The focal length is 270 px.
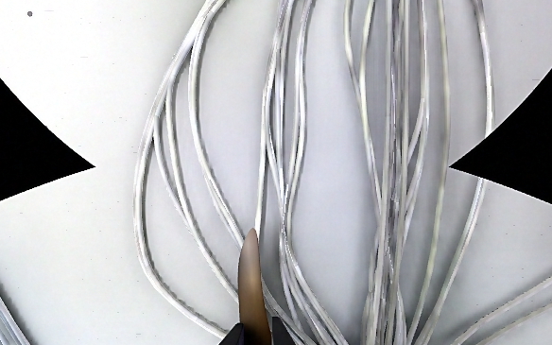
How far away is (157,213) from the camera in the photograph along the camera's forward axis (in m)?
0.127

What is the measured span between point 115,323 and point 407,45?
18.3cm

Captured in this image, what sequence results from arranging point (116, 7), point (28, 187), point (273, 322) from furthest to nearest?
point (116, 7) → point (273, 322) → point (28, 187)

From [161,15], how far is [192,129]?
5.2cm

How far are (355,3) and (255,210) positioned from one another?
0.101 m

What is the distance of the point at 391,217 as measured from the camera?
123 millimetres

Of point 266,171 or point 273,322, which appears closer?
point 273,322

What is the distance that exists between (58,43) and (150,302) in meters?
0.127

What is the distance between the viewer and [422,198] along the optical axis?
125 mm

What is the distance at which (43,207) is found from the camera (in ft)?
0.420

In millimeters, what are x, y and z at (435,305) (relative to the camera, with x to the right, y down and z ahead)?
(73, 61, 125)

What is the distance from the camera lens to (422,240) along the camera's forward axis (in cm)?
12.6

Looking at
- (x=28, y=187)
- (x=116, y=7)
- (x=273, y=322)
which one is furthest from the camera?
(x=116, y=7)

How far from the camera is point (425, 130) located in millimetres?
119

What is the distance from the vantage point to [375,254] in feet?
0.406

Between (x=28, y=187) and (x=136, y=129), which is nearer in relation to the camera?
(x=28, y=187)

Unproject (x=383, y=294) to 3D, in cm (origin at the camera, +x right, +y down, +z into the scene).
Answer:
(4.9, 5.5, 12.4)

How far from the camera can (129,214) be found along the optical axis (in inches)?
5.02

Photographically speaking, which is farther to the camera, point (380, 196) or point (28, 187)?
point (380, 196)

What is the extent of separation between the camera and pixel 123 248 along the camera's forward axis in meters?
0.129

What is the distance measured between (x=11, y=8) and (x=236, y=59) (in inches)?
4.09

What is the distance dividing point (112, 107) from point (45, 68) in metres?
0.035

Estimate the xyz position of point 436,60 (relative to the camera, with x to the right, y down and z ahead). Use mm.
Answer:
(69, -48, 121)
